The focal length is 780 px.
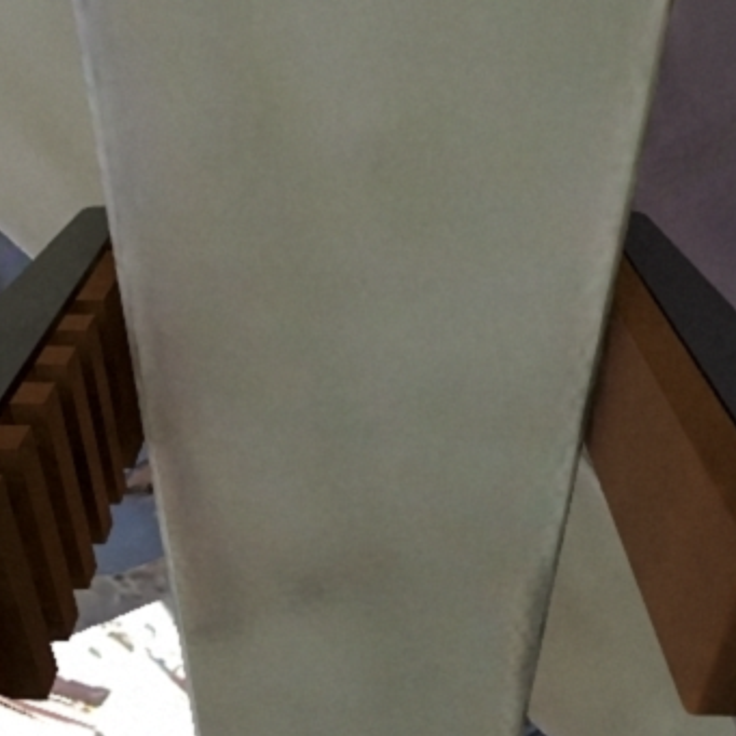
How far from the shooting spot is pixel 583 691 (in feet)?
0.547

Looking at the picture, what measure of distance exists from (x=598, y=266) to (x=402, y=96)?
1.9 centimetres

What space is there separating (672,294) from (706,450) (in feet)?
0.057

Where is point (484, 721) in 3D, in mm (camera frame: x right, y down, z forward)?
(12, 37, 86)

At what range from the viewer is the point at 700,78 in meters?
0.114

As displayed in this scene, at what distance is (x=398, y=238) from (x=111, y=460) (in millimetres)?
27

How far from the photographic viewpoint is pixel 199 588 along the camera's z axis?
74 millimetres

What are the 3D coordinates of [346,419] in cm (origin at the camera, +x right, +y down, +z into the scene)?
(-0.2, 0.4, 6.3)

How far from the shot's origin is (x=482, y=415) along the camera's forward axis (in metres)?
0.063

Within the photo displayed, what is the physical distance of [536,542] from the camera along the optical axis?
0.232 feet

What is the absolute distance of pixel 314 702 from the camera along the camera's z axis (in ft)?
0.276

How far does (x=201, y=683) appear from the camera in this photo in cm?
8.2

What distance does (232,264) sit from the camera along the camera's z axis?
55mm

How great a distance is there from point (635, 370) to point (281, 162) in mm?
28

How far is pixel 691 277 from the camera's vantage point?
60 millimetres

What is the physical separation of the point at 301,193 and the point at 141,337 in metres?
0.017

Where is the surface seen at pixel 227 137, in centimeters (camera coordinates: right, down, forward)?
(-0.9, -1.5, 4.9)
